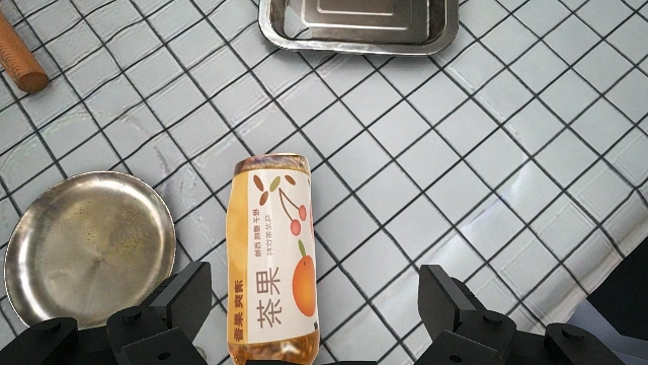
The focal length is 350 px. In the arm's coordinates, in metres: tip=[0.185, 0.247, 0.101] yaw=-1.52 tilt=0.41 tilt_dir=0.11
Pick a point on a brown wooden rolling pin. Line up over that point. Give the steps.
Brown wooden rolling pin: pixel (24, 70)
Spot straight below the gripper: (322, 273)
Error right in the image ≈ -0.265 m
Error up in the image ≈ 0.170 m
Image right, in the arm's axes = (cos(yaw), sin(yaw)) = (cos(-1.52), sin(-1.52)) = (0.051, -0.999)
Image up, in the arm's axes = (-sin(yaw), cos(yaw)) = (0.999, 0.051)
Move = error right × image right + error up × image up = -0.265 × (0.051, -0.999) + 0.170 × (0.999, 0.051) = (0.156, 0.273) m
New position = tip + move = (0.185, 0.247) + (0.156, 0.273) = (0.341, 0.520) m
Length of the move = √(0.156² + 0.273²) = 0.314 m
Lined up to begin with (within 0.02 m)? 0.314 ≥ 0.02, so no
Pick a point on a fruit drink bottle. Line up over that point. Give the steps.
Fruit drink bottle: pixel (275, 186)
Spot straight below the gripper: (322, 273)
Error right in the image ≈ -0.032 m
Error up in the image ≈ 0.059 m
Image right, in the arm's axes = (cos(yaw), sin(yaw)) = (cos(-1.52), sin(-1.52)) = (0.051, -0.999)
Image up, in the arm's axes = (-sin(yaw), cos(yaw)) = (0.999, 0.051)
Move = error right × image right + error up × image up = -0.032 × (0.051, -0.999) + 0.059 × (0.999, 0.051) = (0.057, 0.035) m
New position = tip + move = (0.185, 0.247) + (0.057, 0.035) = (0.242, 0.282) m
Length of the move = √(0.057² + 0.035²) = 0.067 m
Lined up to begin with (within 0.02 m)? 0.067 ≥ 0.02, so no
